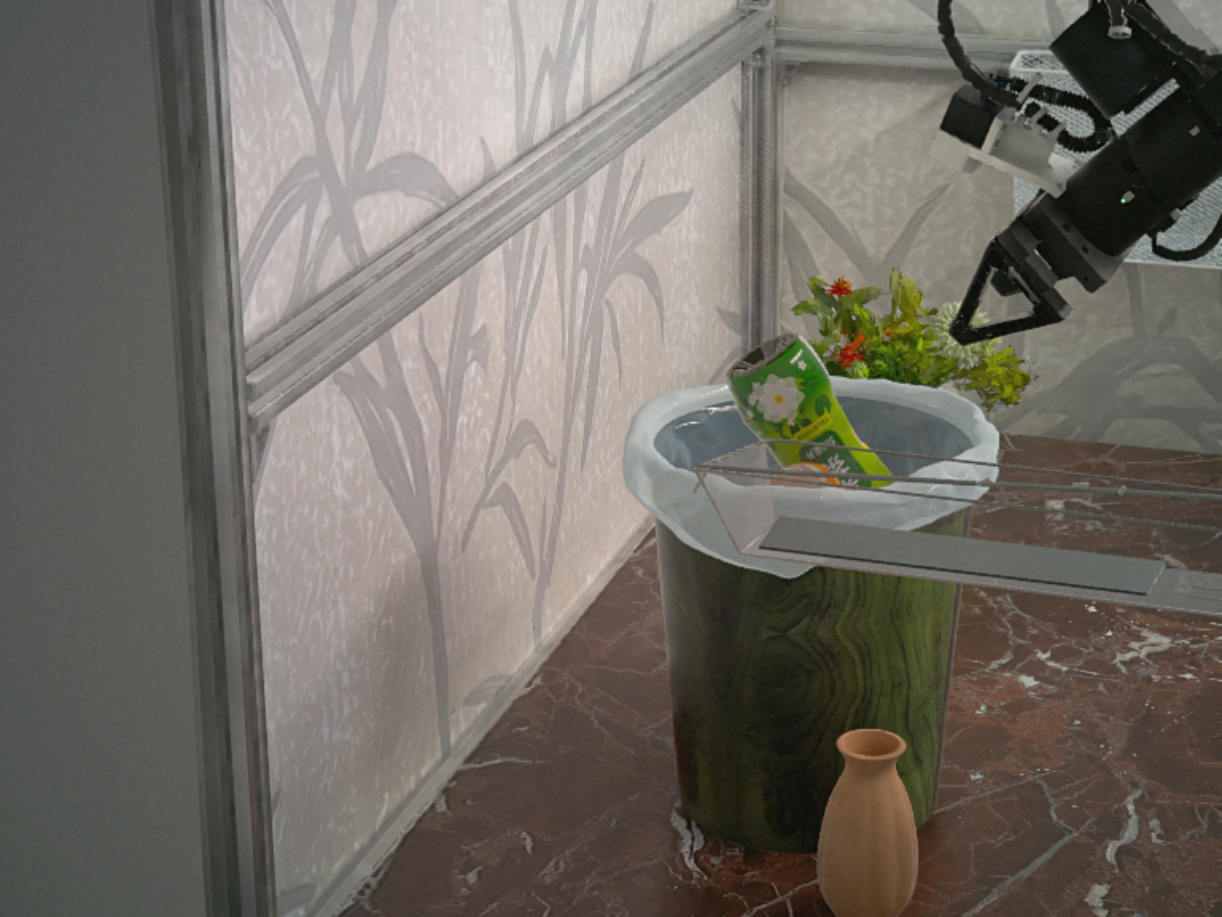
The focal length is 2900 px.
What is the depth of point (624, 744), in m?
2.12
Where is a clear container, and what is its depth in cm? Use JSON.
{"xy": [942, 530], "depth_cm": 151.9}
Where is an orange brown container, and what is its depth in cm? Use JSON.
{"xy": [853, 881], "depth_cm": 184.3}
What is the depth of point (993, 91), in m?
1.80
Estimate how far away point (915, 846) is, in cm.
186.0
